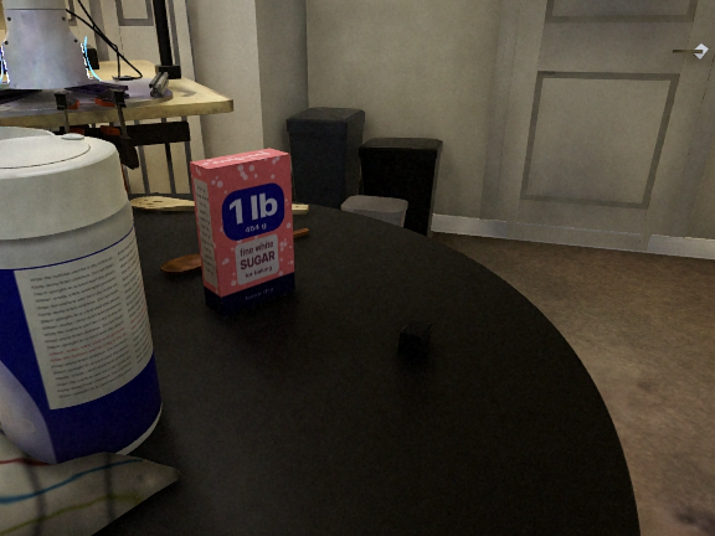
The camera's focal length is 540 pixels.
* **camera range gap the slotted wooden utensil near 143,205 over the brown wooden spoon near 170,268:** 22 centimeters
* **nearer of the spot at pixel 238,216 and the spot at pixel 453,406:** The spot at pixel 453,406
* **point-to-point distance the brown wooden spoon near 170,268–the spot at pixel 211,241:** 15 centimeters
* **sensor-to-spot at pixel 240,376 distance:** 47 centimeters
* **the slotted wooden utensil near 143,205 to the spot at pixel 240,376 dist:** 52 centimeters
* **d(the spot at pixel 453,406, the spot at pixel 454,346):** 9 centimeters
